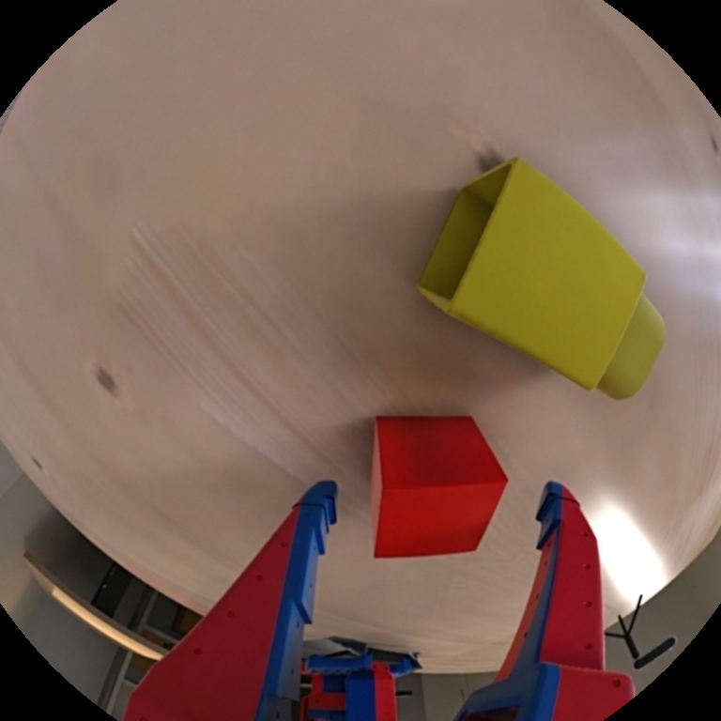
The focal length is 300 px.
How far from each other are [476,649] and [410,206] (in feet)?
1.357

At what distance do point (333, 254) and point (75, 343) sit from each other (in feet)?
0.354

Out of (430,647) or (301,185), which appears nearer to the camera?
(301,185)

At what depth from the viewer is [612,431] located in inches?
3.72

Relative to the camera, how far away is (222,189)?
0.065 meters

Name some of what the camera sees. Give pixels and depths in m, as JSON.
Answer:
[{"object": "hollow yellow block", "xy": [548, 268], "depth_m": 0.043}, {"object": "red cube", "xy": [429, 483], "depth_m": 0.061}]

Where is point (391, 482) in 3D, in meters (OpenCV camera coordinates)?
(0.007, 0.027, 0.062)

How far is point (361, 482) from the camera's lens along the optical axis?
9.9 cm

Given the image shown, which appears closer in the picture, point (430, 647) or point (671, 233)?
point (671, 233)

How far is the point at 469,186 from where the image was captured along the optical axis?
6.0 cm

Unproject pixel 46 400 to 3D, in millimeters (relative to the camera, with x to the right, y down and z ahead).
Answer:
(-159, 20, 90)

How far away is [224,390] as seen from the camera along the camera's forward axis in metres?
0.086

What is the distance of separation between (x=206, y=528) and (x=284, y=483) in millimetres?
59

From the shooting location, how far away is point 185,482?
0.334 feet

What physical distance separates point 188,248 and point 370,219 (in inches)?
2.01

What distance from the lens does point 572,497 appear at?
0.201 ft

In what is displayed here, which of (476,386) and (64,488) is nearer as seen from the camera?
(476,386)

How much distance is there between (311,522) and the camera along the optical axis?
6.1 centimetres
